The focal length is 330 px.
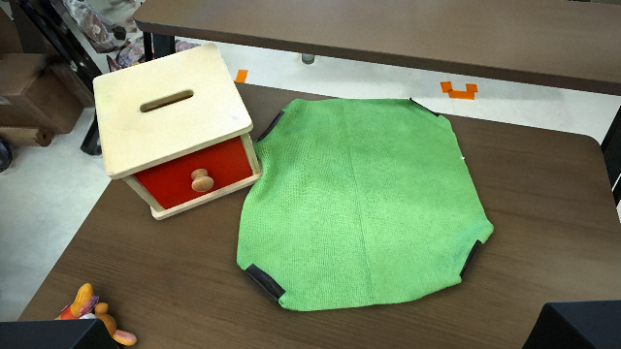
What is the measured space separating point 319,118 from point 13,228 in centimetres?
136.5

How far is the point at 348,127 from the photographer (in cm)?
46.2

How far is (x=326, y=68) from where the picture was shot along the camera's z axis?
1598 mm

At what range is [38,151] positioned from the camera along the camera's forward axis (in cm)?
139.9

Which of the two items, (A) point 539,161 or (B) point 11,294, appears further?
(B) point 11,294

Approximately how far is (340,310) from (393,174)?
0.592ft

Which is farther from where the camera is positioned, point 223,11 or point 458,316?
point 223,11

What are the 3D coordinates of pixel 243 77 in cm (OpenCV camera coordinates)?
(-33.0, -47.7, 159.2)

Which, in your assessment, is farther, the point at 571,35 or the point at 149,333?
the point at 571,35

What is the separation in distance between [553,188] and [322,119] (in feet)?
1.012

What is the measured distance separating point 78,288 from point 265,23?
0.373 m

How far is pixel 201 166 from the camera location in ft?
1.194

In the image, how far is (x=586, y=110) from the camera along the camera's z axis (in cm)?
138.0

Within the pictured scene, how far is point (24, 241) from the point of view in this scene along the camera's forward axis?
3.856 ft

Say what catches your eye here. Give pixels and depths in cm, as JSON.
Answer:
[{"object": "wooden box", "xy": [186, 94], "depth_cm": 36.9}, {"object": "green cloth", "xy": [348, 165], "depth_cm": 43.0}]

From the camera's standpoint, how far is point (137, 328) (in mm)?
338

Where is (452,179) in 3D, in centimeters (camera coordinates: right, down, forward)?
(18.0, 0.7, 41.2)

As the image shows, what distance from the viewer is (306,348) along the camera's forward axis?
12.68 inches
